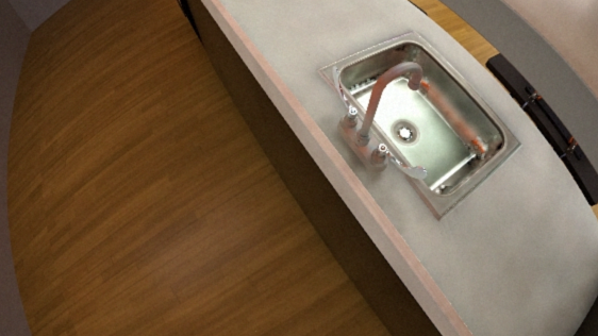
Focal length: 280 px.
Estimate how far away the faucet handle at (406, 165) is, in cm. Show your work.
Physical size ≈ 11.3 cm
Opposite edges: (377, 148), (426, 177)
Size in pixels = sqrt((426 - 377)^2 + (177 - 148)^2) = 57 px
Depth = focal length * physical size / size in pixels = 280 * 11.3 / 57 = 55.5 cm
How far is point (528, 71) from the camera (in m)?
0.108
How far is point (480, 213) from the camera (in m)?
0.591
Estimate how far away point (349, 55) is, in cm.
71.9
